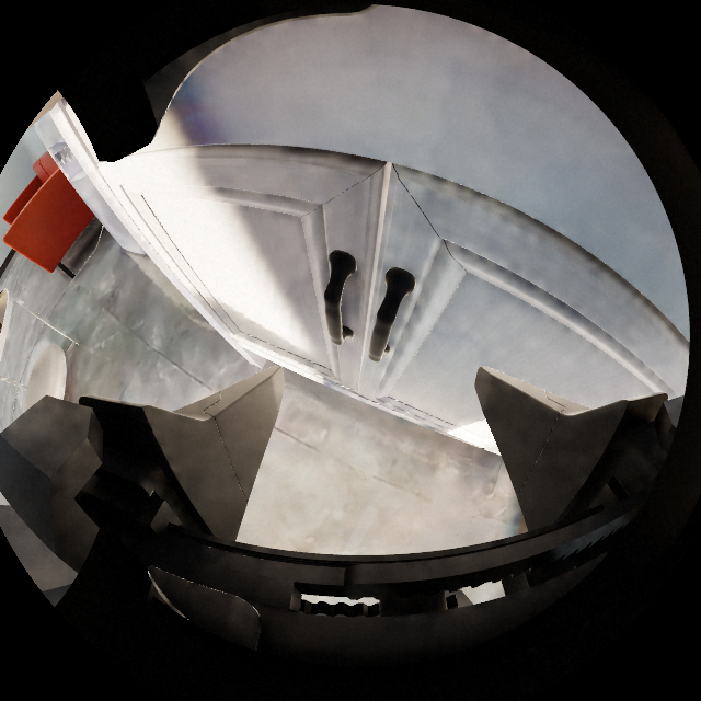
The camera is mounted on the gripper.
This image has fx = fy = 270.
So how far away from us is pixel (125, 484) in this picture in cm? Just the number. 3.9
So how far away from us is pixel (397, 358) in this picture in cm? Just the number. 26.7
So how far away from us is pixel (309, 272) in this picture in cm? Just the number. 21.1
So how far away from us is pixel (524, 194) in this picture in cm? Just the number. 7.5
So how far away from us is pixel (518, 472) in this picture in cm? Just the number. 7.5
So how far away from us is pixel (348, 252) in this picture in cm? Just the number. 15.7
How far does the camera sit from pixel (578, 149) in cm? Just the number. 4.7
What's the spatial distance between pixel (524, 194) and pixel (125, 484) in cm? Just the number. 14.8
